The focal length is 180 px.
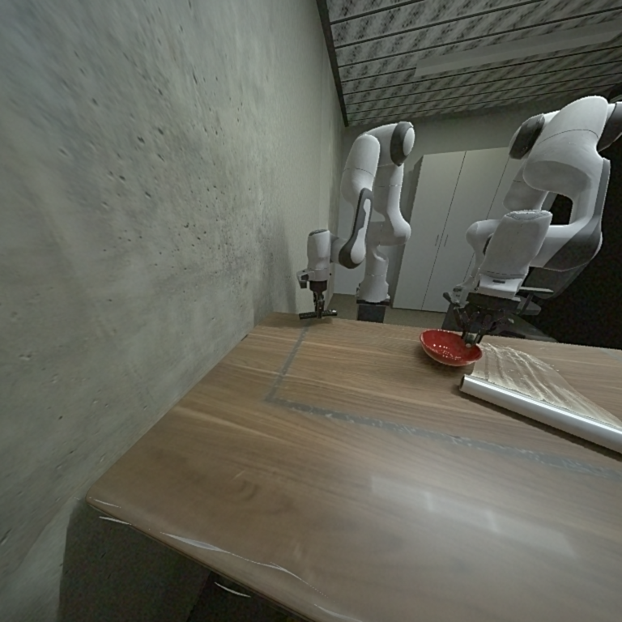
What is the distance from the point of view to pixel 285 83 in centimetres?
83.2

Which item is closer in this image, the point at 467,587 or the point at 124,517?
the point at 467,587

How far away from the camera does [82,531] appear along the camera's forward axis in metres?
0.335

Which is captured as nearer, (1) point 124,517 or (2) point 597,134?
(1) point 124,517

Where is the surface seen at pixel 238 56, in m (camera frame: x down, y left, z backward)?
(-0.765, 0.218, -0.549)

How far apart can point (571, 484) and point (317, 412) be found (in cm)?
45.2

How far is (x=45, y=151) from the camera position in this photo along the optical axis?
24.8 centimetres

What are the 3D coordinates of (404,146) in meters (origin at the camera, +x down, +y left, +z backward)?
(-0.535, -0.305, -0.597)

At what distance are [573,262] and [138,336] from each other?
95.7cm

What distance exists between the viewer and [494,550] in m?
0.254

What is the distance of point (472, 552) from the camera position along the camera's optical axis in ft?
0.827

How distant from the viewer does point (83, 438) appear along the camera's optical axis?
320mm

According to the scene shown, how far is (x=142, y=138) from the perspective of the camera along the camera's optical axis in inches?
13.70

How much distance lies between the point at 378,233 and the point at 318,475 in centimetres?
88.7

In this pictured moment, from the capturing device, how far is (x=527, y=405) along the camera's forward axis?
16.03 inches

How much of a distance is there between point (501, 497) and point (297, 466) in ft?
1.122

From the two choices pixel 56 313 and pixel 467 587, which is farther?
pixel 56 313
